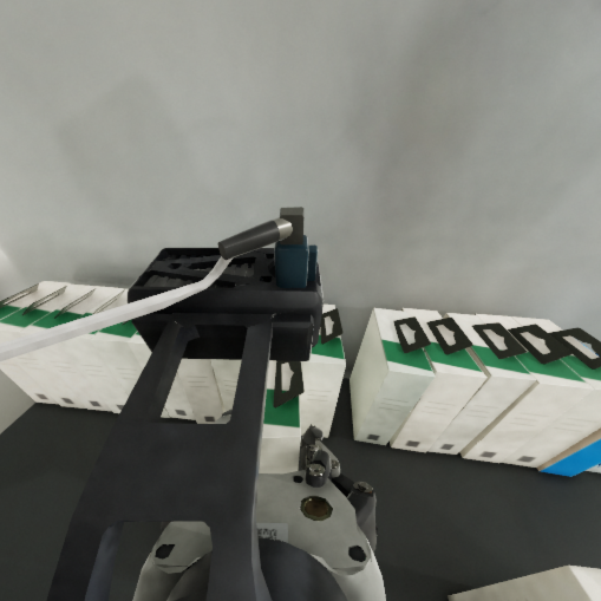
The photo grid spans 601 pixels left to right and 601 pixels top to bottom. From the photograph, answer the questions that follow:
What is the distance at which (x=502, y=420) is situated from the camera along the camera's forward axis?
248 mm

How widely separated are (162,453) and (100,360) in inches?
11.60

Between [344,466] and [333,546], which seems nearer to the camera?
[333,546]

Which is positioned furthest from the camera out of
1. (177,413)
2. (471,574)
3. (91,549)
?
(177,413)

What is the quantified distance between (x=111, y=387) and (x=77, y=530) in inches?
13.01

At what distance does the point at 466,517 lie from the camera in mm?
246

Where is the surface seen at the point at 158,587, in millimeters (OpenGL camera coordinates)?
(-41, -82, -57)

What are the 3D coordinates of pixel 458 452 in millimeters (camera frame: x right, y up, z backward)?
(207, -208, -303)

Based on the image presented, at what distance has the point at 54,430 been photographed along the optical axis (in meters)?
0.283

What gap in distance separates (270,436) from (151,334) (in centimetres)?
10.9

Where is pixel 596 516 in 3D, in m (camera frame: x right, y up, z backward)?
(0.325, -0.243, -0.258)

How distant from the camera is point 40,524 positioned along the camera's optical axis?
20.7cm

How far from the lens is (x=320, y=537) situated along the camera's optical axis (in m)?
0.072

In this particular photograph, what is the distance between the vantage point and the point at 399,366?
220mm

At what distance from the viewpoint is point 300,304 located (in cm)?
7.3

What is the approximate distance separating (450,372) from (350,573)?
7.89 inches

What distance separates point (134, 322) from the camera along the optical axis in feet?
0.229

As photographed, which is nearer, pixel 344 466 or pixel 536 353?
pixel 536 353

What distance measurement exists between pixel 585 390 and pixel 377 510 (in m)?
0.231

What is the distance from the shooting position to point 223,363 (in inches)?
9.05

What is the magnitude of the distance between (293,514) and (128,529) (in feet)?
0.898

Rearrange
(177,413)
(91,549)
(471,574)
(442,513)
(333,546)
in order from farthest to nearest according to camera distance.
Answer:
(177,413) → (442,513) → (471,574) → (333,546) → (91,549)
